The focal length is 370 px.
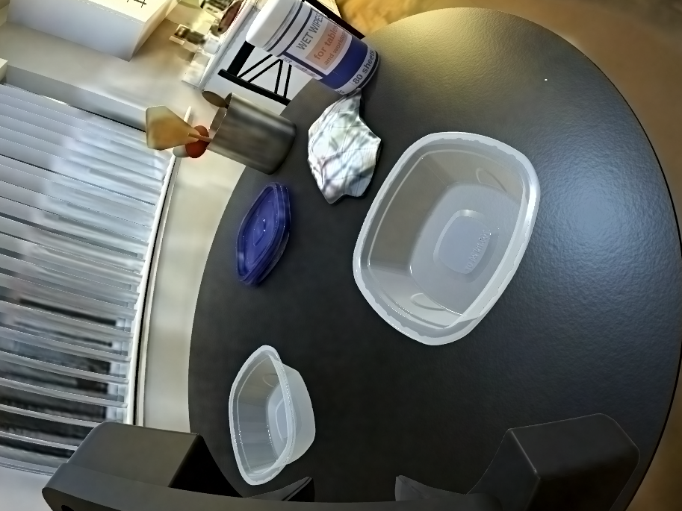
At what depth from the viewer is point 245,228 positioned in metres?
0.786

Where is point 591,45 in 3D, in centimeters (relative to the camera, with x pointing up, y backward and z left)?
(81.4, -99.1, -91.7)

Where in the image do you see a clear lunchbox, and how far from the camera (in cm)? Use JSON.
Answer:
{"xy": [409, 242], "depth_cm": 38.5}

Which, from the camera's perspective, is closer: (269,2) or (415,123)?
(415,123)

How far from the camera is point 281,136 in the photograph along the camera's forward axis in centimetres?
73.0

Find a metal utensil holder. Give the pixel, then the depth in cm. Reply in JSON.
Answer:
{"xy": [264, 133], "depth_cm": 70.9}

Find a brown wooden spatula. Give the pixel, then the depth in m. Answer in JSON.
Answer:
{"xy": [162, 118], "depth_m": 0.620}

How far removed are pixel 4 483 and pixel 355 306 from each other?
44.34 inches

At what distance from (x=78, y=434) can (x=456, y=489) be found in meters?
1.219

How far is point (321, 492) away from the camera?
383mm

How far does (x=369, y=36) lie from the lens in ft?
2.103

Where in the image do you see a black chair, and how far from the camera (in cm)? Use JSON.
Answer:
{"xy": [274, 95], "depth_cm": 136.0}

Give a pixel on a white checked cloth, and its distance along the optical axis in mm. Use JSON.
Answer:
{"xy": [352, 153], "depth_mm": 509}

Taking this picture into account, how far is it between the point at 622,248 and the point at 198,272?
1433mm

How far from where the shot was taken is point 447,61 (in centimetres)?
43.3

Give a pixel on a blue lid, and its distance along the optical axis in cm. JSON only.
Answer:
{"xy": [268, 230], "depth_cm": 67.5}

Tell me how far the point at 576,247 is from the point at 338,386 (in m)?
0.305

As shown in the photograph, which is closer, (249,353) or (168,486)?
(168,486)

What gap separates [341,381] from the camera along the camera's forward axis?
418 mm

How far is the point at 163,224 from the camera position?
4.598ft

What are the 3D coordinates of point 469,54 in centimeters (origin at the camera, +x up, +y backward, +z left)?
(26.1, -40.3, -16.0)

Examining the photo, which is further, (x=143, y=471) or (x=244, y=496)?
(x=244, y=496)

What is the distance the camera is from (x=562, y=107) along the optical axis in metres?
0.283
